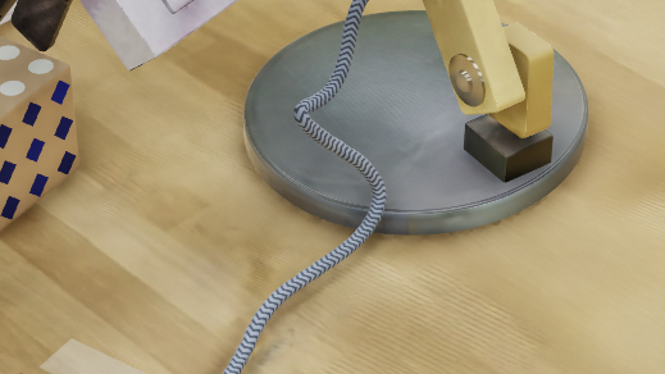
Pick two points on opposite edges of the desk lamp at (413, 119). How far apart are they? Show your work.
True size ~ 14.6 cm
Endpoints: (250, 85), (581, 155)
Size in pixels = sqrt((581 - 250)**2 + (155 - 85)**2) = 338 px
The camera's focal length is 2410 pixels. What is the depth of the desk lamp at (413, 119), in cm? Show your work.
Distance from the camera = focal length * true size / size in pixels = 2410 * 14.6 / 338 = 104.1 cm
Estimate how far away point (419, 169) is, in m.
1.00
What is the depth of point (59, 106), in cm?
101.1
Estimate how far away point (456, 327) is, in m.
0.94
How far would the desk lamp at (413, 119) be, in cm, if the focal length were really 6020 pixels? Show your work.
Distance from the camera = focal length * true size / size in pixels = 6020 * 14.6 / 338 = 260.0 cm
